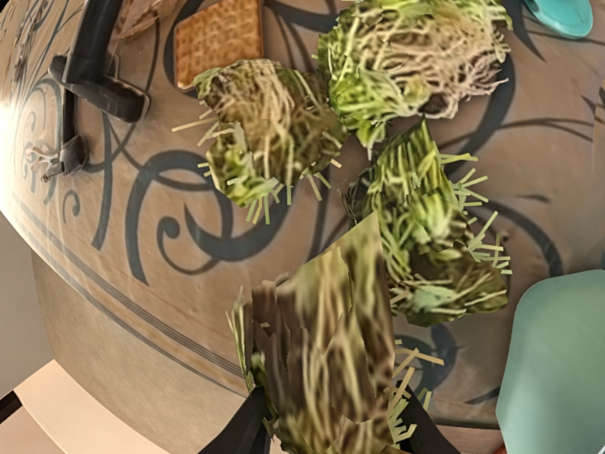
### Can you confirm the teal lid at (570, 21) lies to the right of the end effector?
[a] No [b] Yes
[b] Yes

### On which side, left or right, of the fingers is the long black bar at (96, 45)?
[a] right [b] left
[b] left

### How far does the hand need to go straight ahead to be even with the teal lid at (570, 21)?
[a] 95 millimeters [b] 25 millimeters [c] 49 millimeters
[a] 95 millimeters

### Give the up/down error between the gripper's forward axis and the long black bar at (96, 45), measured in the wrist camera view.
[a] up by 168 millimeters [b] down by 168 millimeters
[a] up by 168 millimeters

### Vertical offset of the teal lid at (570, 21) w.r.t. gripper axis, end-effector frame.
[a] down by 181 millimeters [b] up by 181 millimeters
[b] up by 181 millimeters

